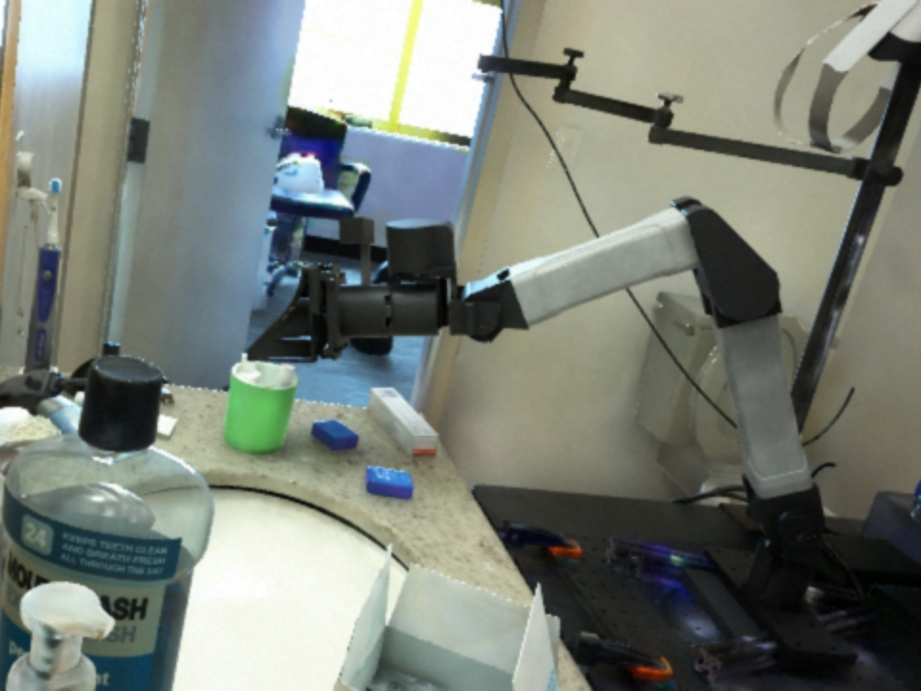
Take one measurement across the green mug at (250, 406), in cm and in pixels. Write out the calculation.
Real size ≈ 7.0 cm
Edges: (228, 401), (289, 416)
Size in pixels = √((289 − 228)² + (416 − 401)²) = 63 px
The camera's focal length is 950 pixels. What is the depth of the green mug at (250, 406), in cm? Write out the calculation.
Depth = focal length × real size ÷ size in pixels = 950 × 7.0 ÷ 63 = 105.6 cm
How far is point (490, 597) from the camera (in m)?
0.523
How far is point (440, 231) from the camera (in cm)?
96.6
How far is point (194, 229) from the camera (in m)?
2.836
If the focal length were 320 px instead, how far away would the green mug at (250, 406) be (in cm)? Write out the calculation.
Depth = focal length × real size ÷ size in pixels = 320 × 7.0 ÷ 63 = 35.6 cm
